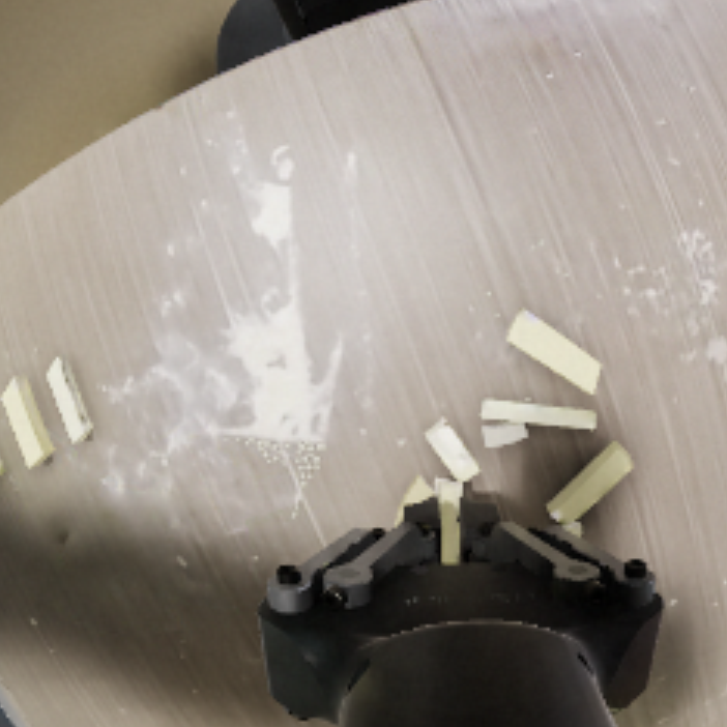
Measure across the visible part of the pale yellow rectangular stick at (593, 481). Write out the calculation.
Physical size ≈ 4.8 cm
Endpoints: (554, 518), (627, 450)
Size in pixels = √((627 − 554)² + (518 − 450)²) = 100 px
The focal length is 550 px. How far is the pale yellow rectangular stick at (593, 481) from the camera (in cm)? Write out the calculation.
Depth = focal length × physical size / size in pixels = 550 × 4.8 / 100 = 26.4 cm
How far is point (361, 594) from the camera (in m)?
0.11
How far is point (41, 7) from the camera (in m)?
1.09
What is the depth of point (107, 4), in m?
1.09
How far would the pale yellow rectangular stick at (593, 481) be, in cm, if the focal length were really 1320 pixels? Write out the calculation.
Depth = focal length × physical size / size in pixels = 1320 × 4.8 / 100 = 63.4 cm
